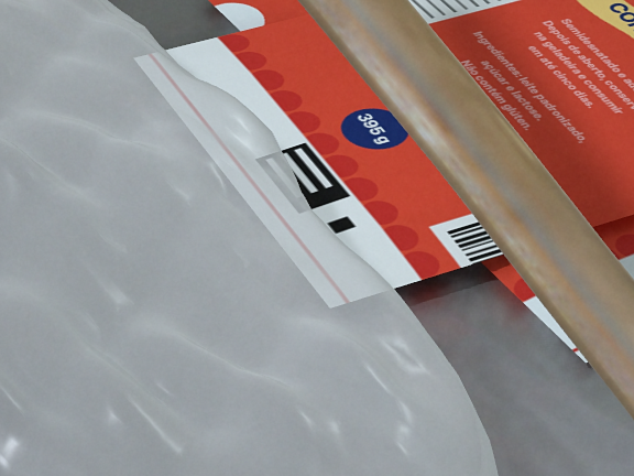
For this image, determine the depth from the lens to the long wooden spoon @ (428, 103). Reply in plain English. Estimated at 34.3cm.
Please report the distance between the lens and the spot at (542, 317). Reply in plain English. 49.7cm or so.
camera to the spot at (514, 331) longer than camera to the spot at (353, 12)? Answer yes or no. Yes
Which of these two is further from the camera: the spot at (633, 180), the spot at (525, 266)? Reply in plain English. That would be the spot at (633, 180).
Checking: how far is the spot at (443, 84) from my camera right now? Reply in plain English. 34.3cm, roughly.
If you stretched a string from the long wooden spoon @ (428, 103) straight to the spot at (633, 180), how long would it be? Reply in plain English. Around 19.4cm, point to point.
